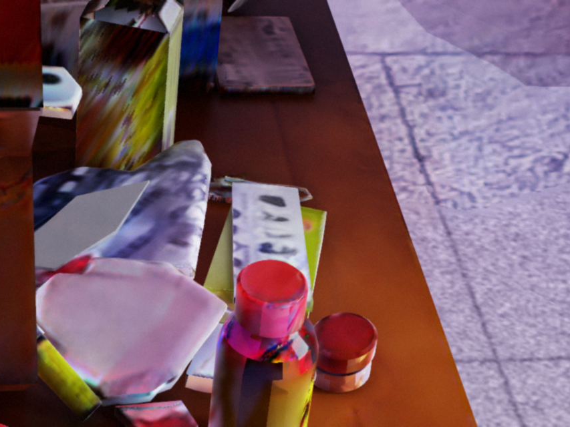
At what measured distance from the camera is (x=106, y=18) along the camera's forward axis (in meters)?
0.85

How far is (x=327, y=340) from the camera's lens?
76.0 cm

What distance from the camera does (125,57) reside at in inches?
32.62

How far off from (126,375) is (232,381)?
71 millimetres

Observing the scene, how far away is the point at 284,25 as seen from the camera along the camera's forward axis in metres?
1.02

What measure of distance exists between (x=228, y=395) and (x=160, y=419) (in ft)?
0.19

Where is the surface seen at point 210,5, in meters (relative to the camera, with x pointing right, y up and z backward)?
(-0.042, 0.116, -0.925)

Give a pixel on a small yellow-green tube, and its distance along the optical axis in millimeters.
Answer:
(49,369), 726 millimeters

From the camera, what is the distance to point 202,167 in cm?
83.3

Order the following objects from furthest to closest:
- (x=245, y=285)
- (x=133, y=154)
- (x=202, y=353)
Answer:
1. (x=133, y=154)
2. (x=202, y=353)
3. (x=245, y=285)

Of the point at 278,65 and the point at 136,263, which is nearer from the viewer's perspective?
the point at 136,263

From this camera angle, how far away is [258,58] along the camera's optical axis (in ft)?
3.23

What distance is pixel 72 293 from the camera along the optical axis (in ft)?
2.48

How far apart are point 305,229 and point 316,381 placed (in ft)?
0.30

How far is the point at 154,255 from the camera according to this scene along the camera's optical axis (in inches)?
30.66

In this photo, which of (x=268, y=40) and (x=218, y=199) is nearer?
(x=218, y=199)

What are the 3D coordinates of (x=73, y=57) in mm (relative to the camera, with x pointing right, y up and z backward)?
(-117, 87, -923)

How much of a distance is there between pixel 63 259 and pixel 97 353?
0.06 meters
